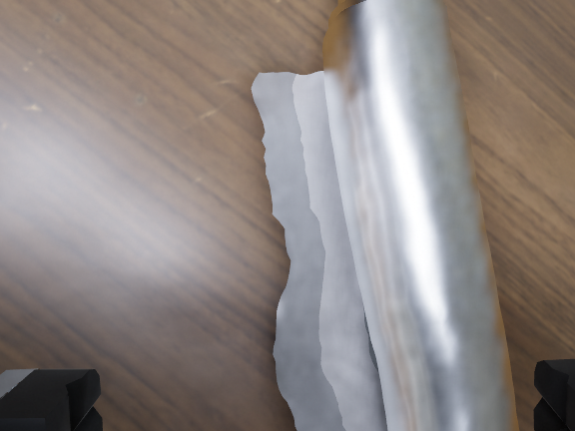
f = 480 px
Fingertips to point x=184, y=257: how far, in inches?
4.6

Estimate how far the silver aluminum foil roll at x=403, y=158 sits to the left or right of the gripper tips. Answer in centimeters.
3.0 right

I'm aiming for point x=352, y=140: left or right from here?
right

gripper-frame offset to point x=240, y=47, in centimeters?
3.2 left; 8.3 up; 12.7 forward

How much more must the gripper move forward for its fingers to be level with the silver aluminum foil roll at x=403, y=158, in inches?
3.1

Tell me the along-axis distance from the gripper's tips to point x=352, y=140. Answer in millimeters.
89

